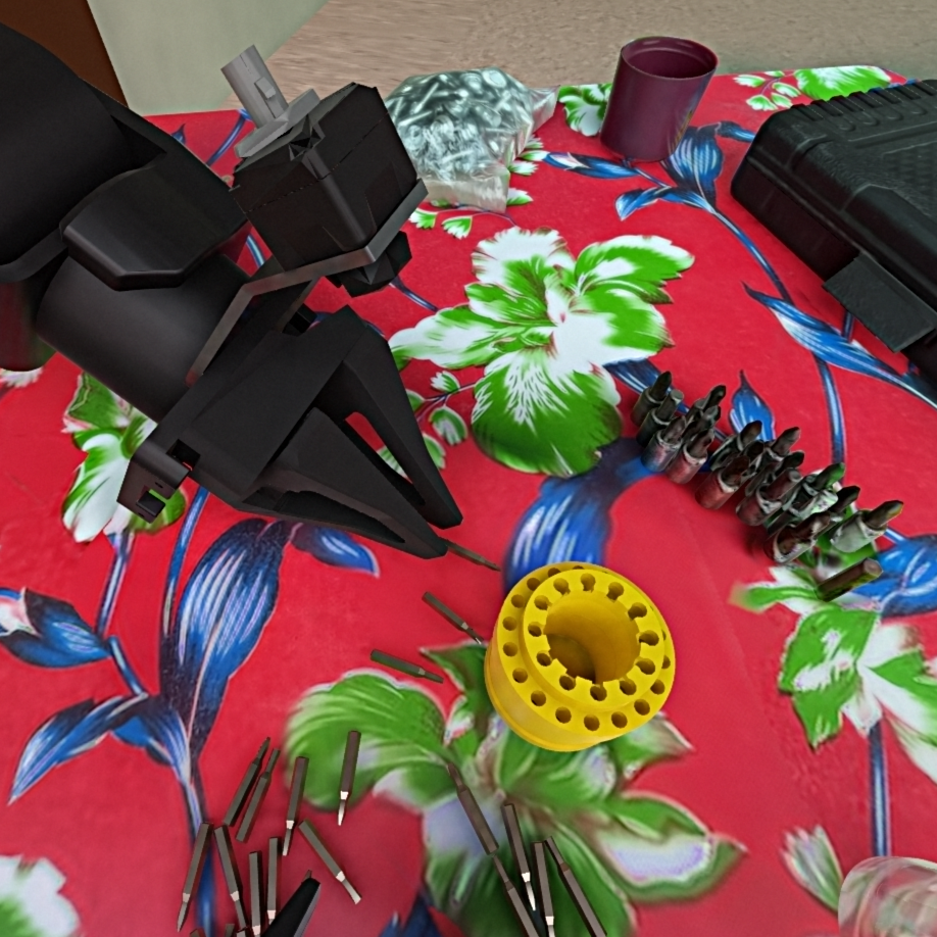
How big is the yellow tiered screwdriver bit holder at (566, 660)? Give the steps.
Real span ≈ 5.0 cm
Opposite edges: (540, 567), (609, 739)
Apparent span = √((609 − 540)² + (739 − 567)²) = 185 px
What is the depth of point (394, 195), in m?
0.111
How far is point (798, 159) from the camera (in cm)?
29.7
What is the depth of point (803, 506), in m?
0.211
